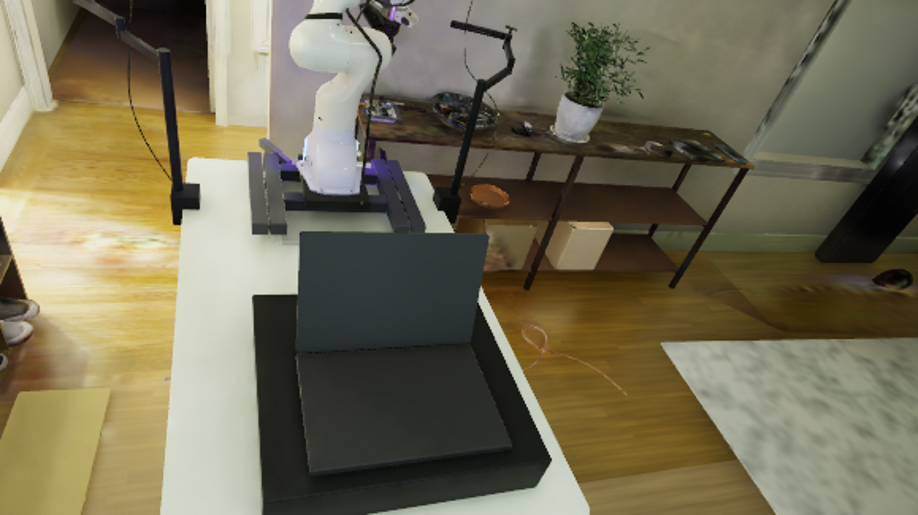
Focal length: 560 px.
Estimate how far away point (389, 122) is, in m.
2.10
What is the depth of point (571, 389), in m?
2.31
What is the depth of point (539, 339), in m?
2.50
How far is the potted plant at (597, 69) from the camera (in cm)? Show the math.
Physical span ≈ 45.7 cm
Edge pixels: (585, 142), (604, 27)
Span in pixels = √((604 - 585)² + (142 - 27)²) = 117 px
Distance from the camera = focal length · physical span / span in pixels = 560 · 45.7 / 117 = 218.7 cm
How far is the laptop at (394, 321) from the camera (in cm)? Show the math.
Physical span ≈ 38.3 cm
Edge pixels: (385, 233), (410, 462)
Span in pixels = √((410 - 385)² + (462 - 233)²) = 230 px
Distance from the camera = focal length · physical span / span in pixels = 560 · 38.3 / 230 = 93.3 cm
